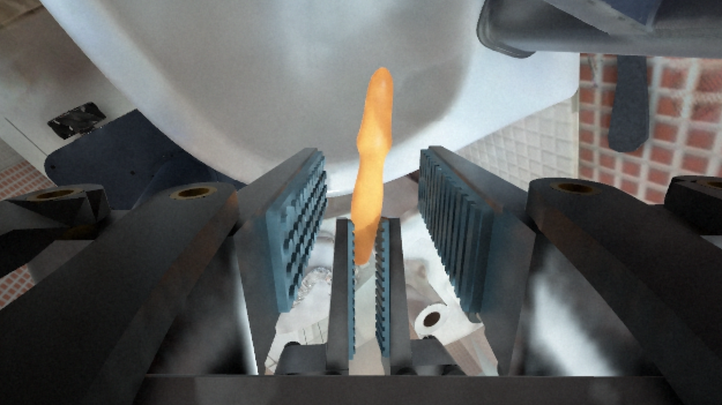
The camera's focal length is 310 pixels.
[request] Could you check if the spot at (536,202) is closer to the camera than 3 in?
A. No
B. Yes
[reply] B. Yes
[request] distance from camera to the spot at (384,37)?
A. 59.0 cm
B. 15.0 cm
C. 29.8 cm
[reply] C. 29.8 cm
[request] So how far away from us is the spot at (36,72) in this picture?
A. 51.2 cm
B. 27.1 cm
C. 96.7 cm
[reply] C. 96.7 cm
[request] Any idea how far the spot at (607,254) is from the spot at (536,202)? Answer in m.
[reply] 0.016 m
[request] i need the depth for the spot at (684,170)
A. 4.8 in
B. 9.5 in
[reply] B. 9.5 in
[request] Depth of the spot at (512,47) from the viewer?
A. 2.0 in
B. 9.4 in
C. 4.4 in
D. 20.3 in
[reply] B. 9.4 in
